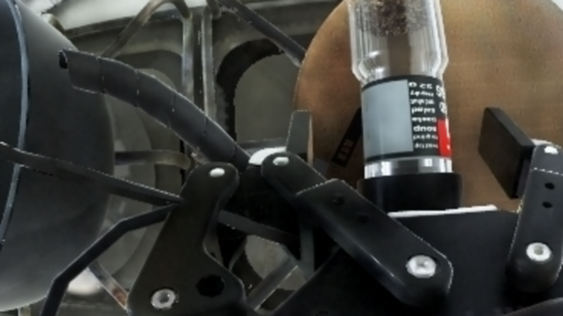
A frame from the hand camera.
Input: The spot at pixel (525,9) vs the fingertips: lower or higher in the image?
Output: In the image, the spot at pixel (525,9) appears higher than the fingertips.
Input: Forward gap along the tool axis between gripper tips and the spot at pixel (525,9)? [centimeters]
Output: 5 centimeters.
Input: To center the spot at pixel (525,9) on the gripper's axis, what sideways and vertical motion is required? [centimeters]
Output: Right by 8 centimeters, up by 4 centimeters.
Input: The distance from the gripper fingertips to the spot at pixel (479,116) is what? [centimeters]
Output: 5 centimeters.
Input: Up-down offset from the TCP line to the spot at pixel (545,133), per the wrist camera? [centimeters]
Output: Down by 1 centimeter.
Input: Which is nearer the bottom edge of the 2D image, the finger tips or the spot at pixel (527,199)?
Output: The spot at pixel (527,199) is nearer the bottom of the 2D image than the finger tips.
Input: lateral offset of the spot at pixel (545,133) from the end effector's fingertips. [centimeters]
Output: Right by 8 centimeters.
